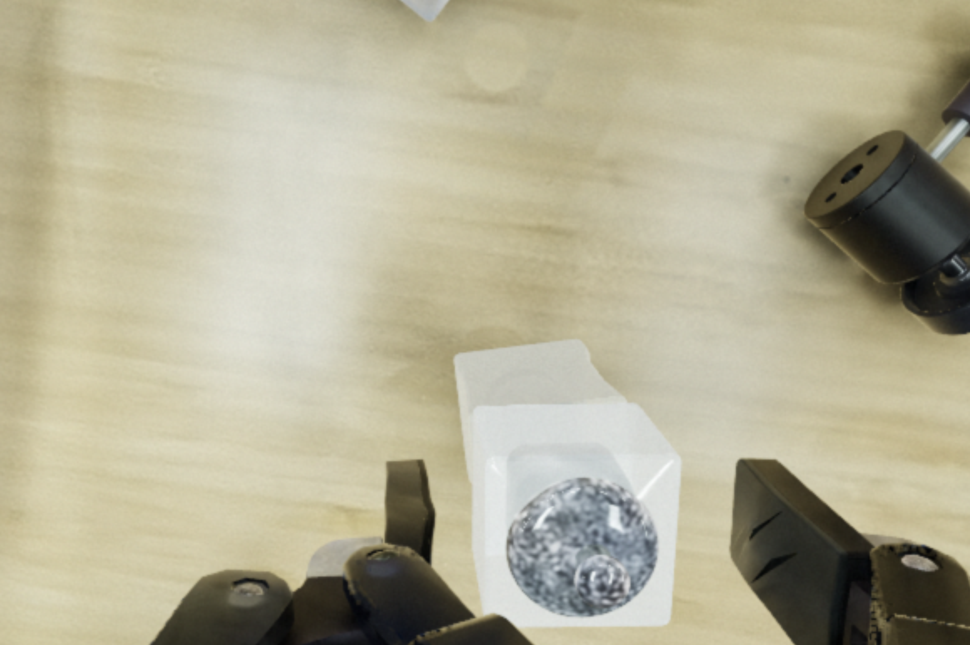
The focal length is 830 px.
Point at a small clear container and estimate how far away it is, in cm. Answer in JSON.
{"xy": [527, 450], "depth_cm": 15.9}
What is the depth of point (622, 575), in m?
0.147
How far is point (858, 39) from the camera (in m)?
0.210
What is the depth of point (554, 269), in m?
0.226
